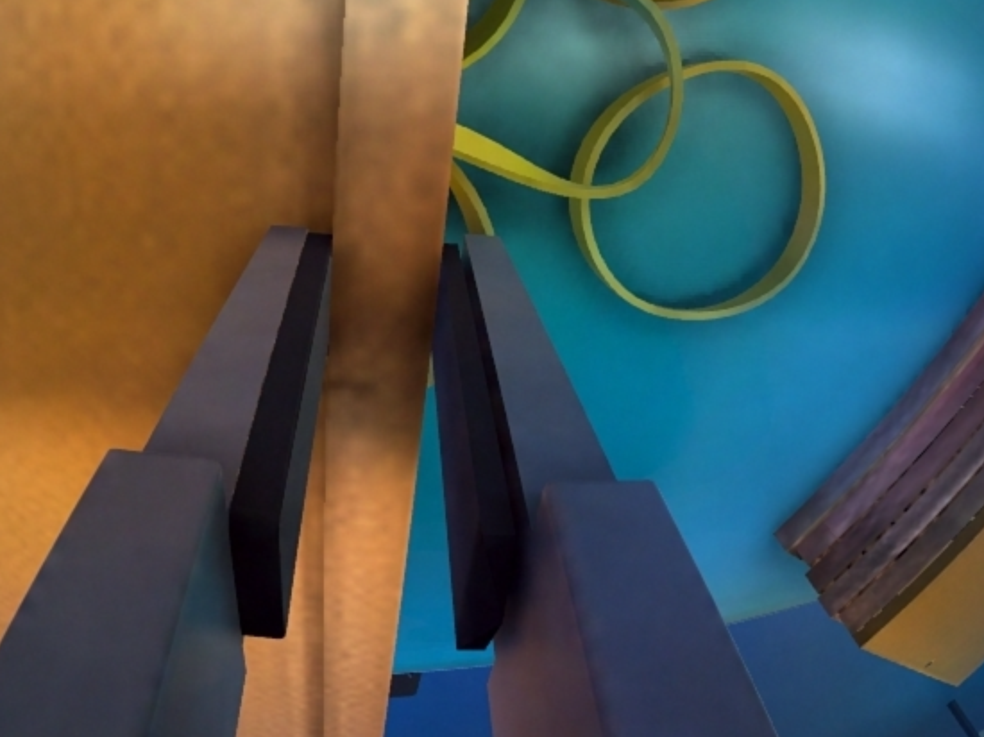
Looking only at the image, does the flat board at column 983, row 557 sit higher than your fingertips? no
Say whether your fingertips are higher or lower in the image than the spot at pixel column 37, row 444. higher
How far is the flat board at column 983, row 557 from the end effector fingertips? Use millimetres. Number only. 246
